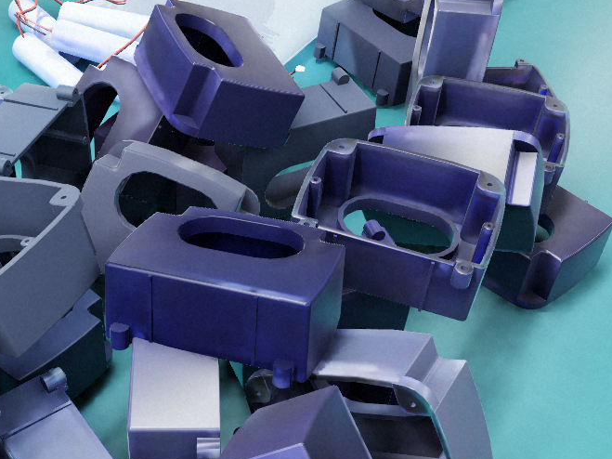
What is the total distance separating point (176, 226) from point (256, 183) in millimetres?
125

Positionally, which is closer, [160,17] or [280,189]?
[160,17]

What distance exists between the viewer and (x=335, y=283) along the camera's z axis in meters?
0.32

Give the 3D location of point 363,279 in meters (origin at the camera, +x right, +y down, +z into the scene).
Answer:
(0.022, 0.020, 0.356)

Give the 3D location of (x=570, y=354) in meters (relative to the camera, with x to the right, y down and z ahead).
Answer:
(0.122, 0.058, 0.430)

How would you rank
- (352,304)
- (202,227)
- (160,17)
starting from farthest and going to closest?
(160,17) → (352,304) → (202,227)

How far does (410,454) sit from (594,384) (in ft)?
0.39

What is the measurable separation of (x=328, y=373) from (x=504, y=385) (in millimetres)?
138

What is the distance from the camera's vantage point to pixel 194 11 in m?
0.44

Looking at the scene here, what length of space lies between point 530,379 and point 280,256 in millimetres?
142

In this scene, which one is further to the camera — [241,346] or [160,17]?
[160,17]

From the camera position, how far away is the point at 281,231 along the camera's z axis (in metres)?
0.34

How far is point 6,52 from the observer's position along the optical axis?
576 mm

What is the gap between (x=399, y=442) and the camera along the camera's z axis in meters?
0.34

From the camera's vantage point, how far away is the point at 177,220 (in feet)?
1.10

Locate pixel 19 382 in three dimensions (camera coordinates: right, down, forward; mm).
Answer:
(-112, 60, 341)

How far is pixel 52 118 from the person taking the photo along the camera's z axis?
381 millimetres

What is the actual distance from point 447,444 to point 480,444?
2.7 cm

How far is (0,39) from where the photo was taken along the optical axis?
23.11 inches

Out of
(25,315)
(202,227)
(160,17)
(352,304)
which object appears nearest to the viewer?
(25,315)

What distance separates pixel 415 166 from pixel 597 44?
31.2cm

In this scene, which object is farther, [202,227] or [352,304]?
[352,304]

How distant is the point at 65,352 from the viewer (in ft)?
1.17
